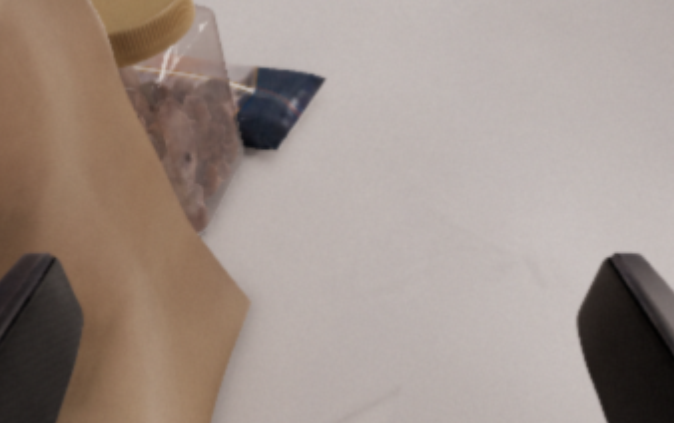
The spot at 122,66 is more remote from the camera than the spot at 32,204 by 16.4 centimetres.
The depth of the spot at 80,2 is 19.8 centimetres.
Of the spot at 248,298 and the spot at 18,302, the one with the larger depth is the spot at 248,298.
From the camera's viewpoint, the farther of the spot at 30,186 and the spot at 78,200 is the spot at 78,200.
The estimated distance from the spot at 248,298 to the spot at 78,200 is 18.9 centimetres.
